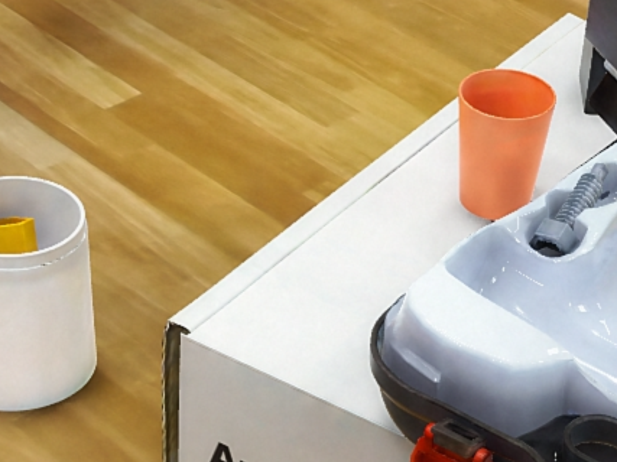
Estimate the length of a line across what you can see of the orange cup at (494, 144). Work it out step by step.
Actual size ≈ 3.5 cm
Edges: (458, 144), (544, 144)
Size in pixels = 544 - 458 = 86 px
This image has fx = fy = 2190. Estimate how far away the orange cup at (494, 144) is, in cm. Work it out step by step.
Distance = focal length * actual size / size in pixels = 2190 * 3.5 / 86 = 89.1 cm
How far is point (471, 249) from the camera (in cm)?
80.1
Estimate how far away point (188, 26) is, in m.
1.276
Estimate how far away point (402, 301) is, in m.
0.792
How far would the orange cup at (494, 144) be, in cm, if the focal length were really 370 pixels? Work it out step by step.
Distance = focal length * actual size / size in pixels = 370 * 3.5 / 86 = 15.1 cm
